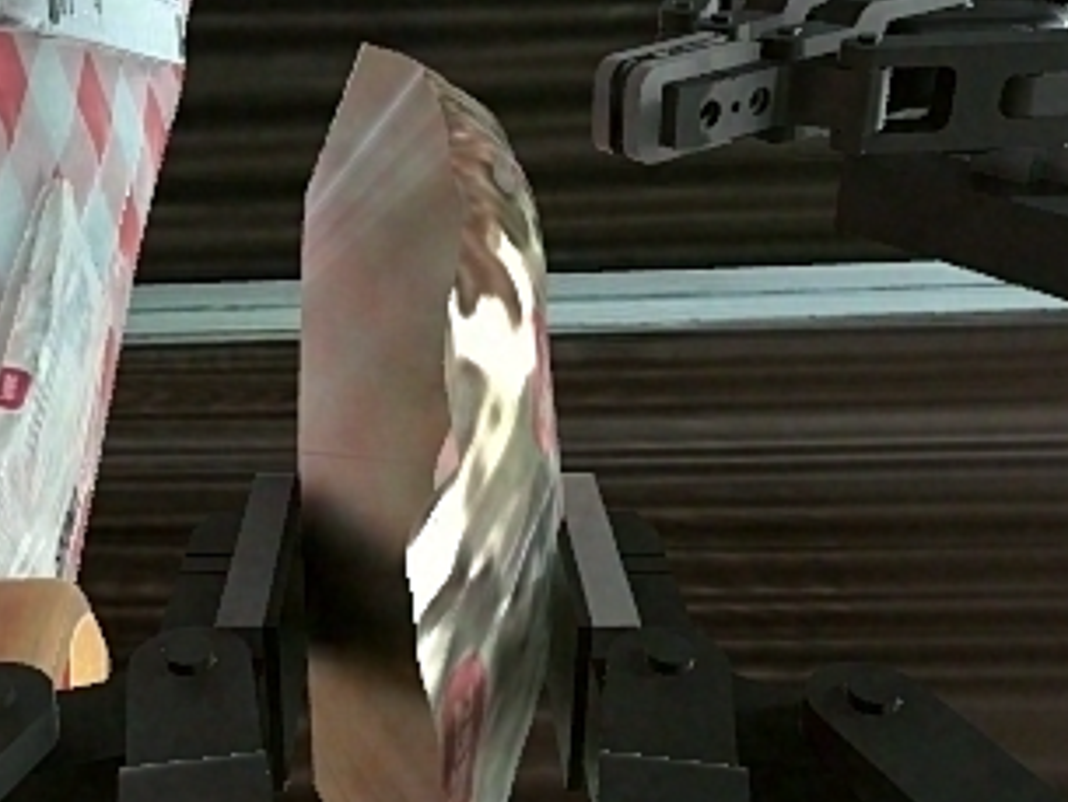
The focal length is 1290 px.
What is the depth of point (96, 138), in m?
0.57
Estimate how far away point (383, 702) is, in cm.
14.2
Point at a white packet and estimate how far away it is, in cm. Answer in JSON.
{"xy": [36, 376], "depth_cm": 44.1}
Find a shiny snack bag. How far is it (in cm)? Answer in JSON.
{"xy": [386, 499], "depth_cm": 12.8}
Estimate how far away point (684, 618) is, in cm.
14.2
